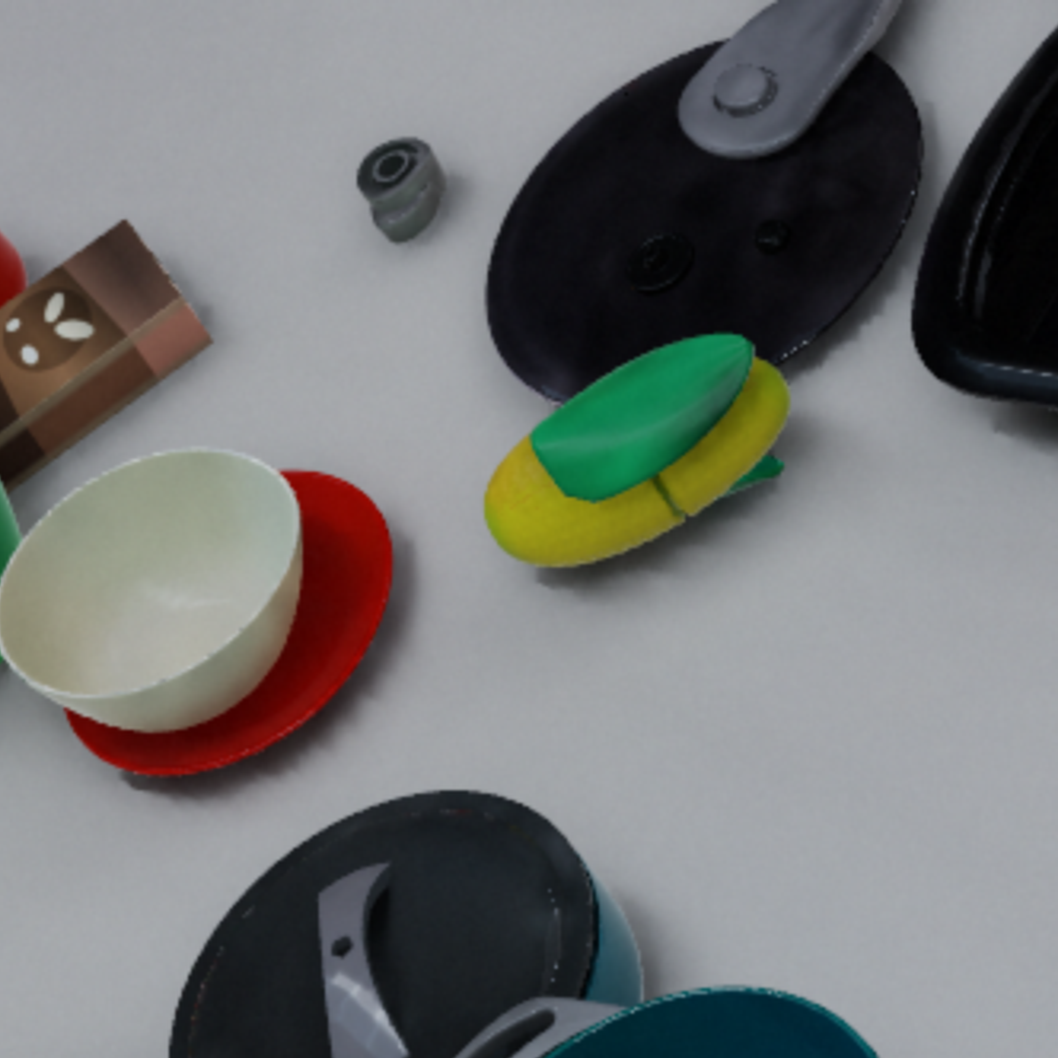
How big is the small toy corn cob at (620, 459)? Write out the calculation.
Physical size ≈ 8.1 cm
Opposite edges: (487, 526), (783, 378)
Apparent size = √((783 − 487)² + (526 − 378)²) = 331 px
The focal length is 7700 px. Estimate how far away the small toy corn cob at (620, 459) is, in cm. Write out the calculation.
Depth = focal length × physical size ÷ apparent size = 7700 × 8.1 ÷ 331 = 188.4 cm
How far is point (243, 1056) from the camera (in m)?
1.805
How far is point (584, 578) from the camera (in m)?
1.901
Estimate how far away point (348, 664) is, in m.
1.907
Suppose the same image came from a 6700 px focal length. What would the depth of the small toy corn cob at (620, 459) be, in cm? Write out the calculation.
Depth = focal length × physical size ÷ apparent size = 6700 × 8.1 ÷ 331 = 164.0 cm
